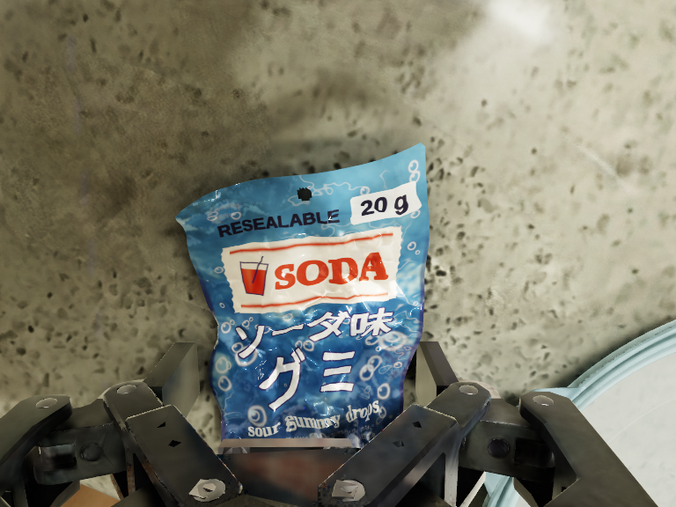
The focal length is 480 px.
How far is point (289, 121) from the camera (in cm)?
16.4
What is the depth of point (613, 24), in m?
0.16
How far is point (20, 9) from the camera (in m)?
0.16
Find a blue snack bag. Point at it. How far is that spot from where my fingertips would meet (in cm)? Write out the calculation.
Where the fingertips would meet: pixel (310, 354), depth ≈ 19.0 cm
Blue snack bag: pixel (304, 334), depth ≈ 16.6 cm
Ahead = object depth - fingertip depth = 16.6 - 19.0 = -2.4 cm
Right of the fingertips ≈ -0.1 cm
Down from the fingertips ≈ -1.2 cm
Total distance = √(ahead² + right² + down²) = √((-2.4)² + (-0.1)² + (-1.2)²) = 2.7 cm
